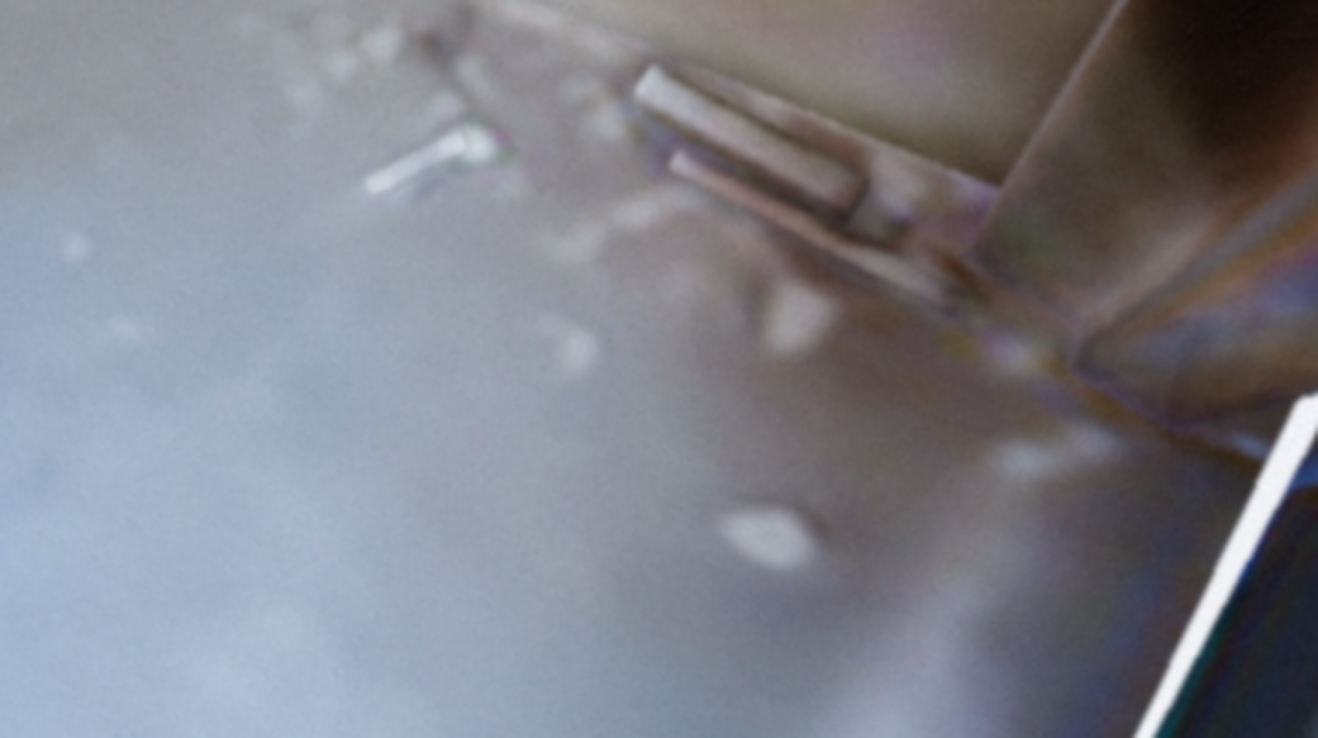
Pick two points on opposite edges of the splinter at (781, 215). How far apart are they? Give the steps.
Real span ≈ 12.3 cm
Endpoints: (673, 161), (962, 306)
Span in the image = √((962 - 673)² + (306 - 161)²) = 323 px
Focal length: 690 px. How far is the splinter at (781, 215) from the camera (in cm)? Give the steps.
Distance from the camera = focal length · real span / span in the image = 690 · 12.3 / 323 = 26.3 cm
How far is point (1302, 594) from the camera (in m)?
0.21
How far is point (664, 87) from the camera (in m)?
0.27
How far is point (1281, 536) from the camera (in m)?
0.24
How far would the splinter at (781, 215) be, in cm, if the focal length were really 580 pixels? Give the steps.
Distance from the camera = focal length · real span / span in the image = 580 · 12.3 / 323 = 22.1 cm
